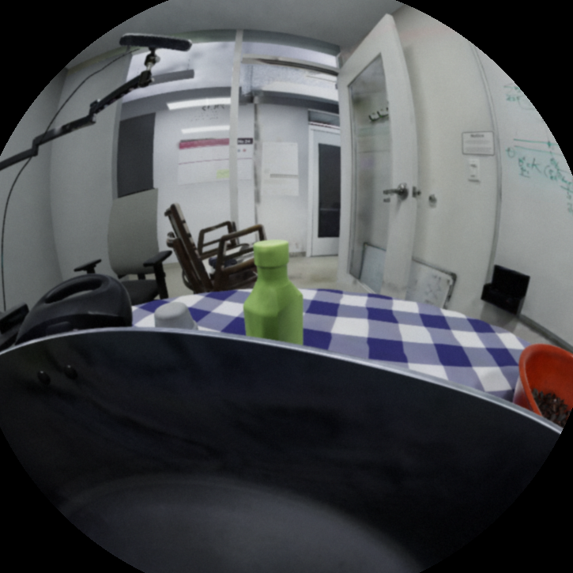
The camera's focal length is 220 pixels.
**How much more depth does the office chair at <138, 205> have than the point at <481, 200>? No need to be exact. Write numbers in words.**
thirty-seven centimetres

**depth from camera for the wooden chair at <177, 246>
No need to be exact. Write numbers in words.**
eighty-eight centimetres

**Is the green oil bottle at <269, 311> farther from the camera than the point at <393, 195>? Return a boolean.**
false

